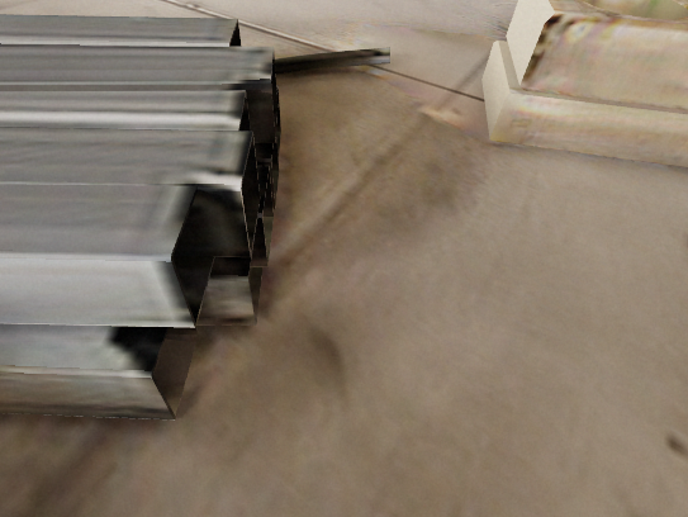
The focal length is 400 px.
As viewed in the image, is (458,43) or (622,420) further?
(458,43)

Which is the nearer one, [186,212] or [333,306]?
[186,212]

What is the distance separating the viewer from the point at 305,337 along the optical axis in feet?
0.371

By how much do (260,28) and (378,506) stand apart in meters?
0.269

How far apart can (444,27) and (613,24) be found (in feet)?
0.498

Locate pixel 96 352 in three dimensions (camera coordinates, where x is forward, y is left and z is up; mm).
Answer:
(82, 51, -19)

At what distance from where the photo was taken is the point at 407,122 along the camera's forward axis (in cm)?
18.7

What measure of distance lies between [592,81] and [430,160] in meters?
0.067

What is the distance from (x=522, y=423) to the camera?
0.104 metres

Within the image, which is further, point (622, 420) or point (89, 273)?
point (622, 420)

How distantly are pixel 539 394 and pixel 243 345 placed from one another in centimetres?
7.7

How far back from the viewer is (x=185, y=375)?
0.103m

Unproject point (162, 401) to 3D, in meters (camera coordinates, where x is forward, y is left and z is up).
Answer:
(0.089, 0.040, -0.031)

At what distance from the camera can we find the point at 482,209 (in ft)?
0.496

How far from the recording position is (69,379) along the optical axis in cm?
8.1

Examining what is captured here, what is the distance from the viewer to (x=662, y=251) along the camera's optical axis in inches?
5.65

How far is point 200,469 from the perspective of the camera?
9.1cm

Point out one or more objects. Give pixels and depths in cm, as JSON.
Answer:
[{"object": "tube", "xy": [15, 114], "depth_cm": 9.6}, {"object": "short aluminium profile", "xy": [5, 278], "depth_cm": 7.1}]
